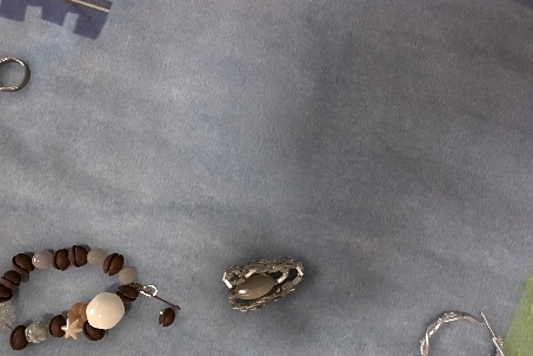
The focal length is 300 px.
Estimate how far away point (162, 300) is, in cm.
16.1
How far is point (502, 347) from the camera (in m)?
0.15
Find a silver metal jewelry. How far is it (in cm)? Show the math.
Pixel: (259, 288)
Edge pixels: (227, 291), (302, 275)
Size in the image = √((302 − 227)² + (291 − 275)²) = 77 px
Real size ≈ 4.2 cm
Distance from the camera = focal length × real size ÷ size in the image = 300 × 4.2 ÷ 77 = 16.4 cm
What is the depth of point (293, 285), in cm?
16.3
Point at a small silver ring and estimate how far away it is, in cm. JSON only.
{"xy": [12, 90], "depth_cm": 16.2}
